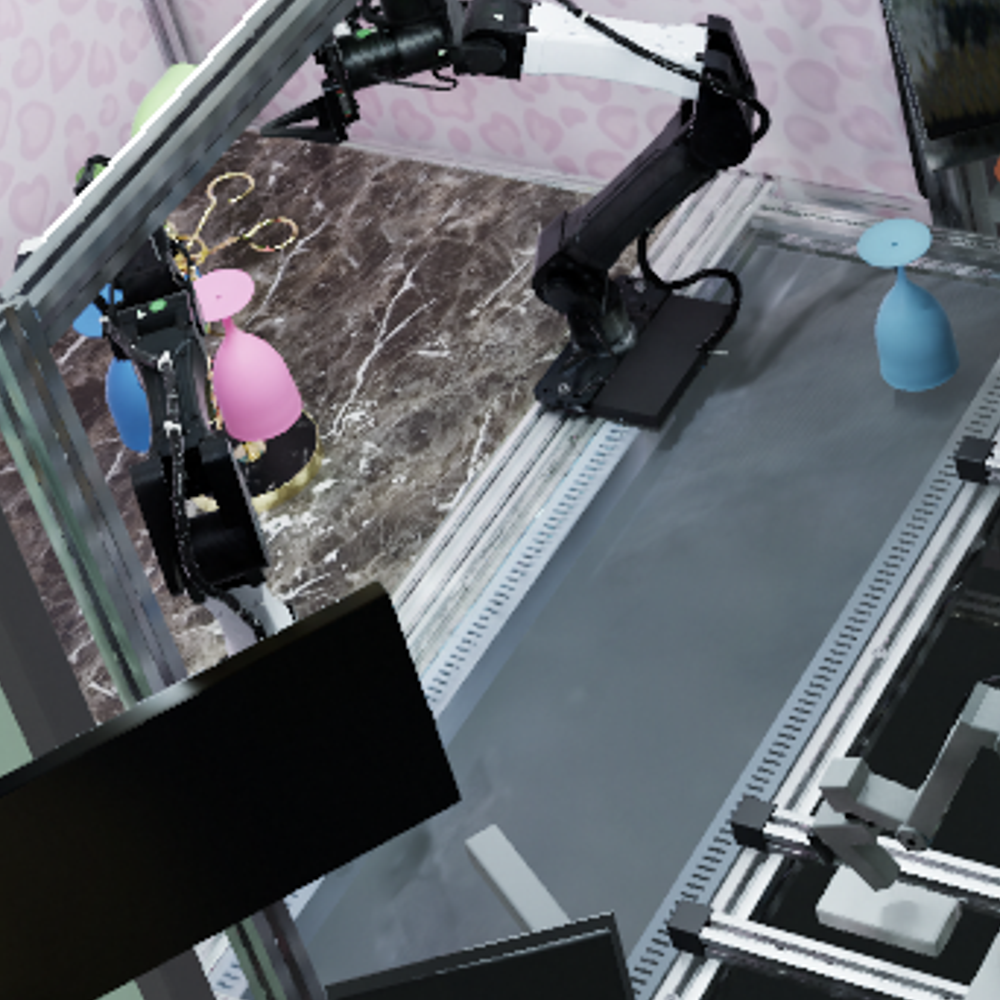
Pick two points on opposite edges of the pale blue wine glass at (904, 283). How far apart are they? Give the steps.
True size ≈ 18.1 cm
Endpoints: (892, 219), (924, 388)
Size in pixels = √((924 - 892)² + (388 - 219)²) = 172 px
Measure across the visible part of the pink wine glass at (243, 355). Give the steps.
True size ≈ 18.3 cm
Endpoints: (216, 272), (271, 438)
Size in pixels = √((271 - 216)² + (438 - 272)²) = 175 px
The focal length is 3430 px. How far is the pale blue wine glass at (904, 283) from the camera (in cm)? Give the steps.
Distance = focal length × true size / size in pixels = 3430 × 18.1 / 172 = 360.9 cm
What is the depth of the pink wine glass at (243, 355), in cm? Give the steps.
Distance = focal length × true size / size in pixels = 3430 × 18.3 / 175 = 358.7 cm
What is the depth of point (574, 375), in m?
3.633
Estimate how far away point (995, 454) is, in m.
3.389
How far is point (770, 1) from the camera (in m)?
3.704
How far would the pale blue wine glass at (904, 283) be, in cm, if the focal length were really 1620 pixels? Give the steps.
Distance = focal length × true size / size in pixels = 1620 × 18.1 / 172 = 170.5 cm
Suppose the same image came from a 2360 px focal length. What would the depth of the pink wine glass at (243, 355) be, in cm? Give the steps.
Distance = focal length × true size / size in pixels = 2360 × 18.3 / 175 = 246.8 cm
